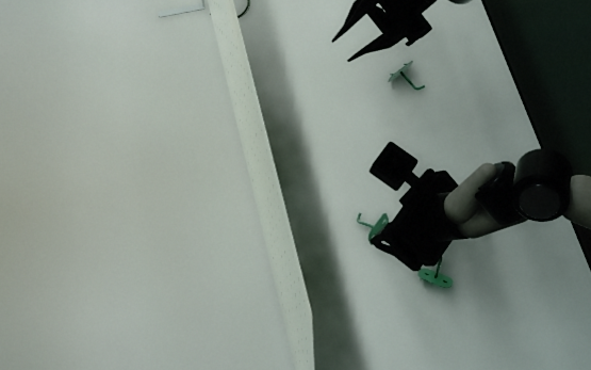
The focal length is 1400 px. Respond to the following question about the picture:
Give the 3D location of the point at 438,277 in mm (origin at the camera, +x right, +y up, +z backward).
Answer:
(178, -115, -1740)

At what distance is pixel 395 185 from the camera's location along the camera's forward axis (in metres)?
1.611

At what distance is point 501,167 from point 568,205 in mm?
95

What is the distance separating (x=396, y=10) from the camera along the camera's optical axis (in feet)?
5.631

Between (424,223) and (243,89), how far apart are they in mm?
262

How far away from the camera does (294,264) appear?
1384mm

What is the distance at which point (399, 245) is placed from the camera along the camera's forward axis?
164.7cm

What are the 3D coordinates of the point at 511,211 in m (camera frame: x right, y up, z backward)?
(0.242, -0.030, -1.563)

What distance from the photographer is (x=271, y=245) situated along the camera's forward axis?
5.488ft

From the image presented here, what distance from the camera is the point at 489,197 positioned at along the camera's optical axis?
1.558m

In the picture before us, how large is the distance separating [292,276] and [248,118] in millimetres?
257

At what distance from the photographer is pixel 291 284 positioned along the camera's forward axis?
4.838 ft

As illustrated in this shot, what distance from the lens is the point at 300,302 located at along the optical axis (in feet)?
4.580

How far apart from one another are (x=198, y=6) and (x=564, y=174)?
0.690 metres

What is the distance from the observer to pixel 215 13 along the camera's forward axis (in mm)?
1860

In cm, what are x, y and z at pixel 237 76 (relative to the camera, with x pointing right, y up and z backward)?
(-6.8, 12.9, -166.4)

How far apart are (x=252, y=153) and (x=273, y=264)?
141mm

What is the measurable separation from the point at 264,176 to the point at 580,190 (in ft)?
1.139
